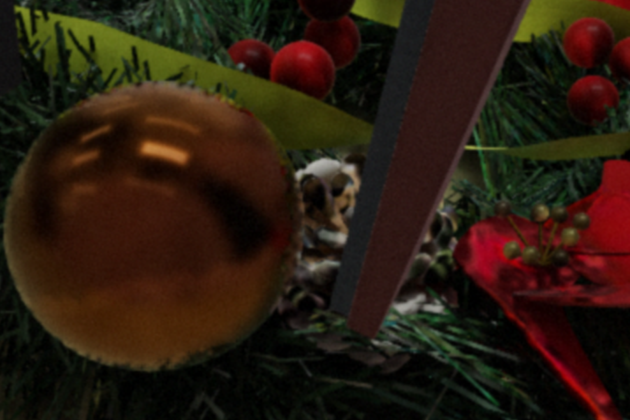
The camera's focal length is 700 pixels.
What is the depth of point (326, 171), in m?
0.153
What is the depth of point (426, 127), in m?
0.076
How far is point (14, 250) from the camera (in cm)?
10.3
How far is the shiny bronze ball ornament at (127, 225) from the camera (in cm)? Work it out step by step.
True size: about 4.4 cm
Opposite edges: (3, 225), (304, 225)
Apparent size = 304 - 3 = 301 px
Distance = focal length * true size / apparent size = 700 * 4.4 / 301 = 10.2 cm
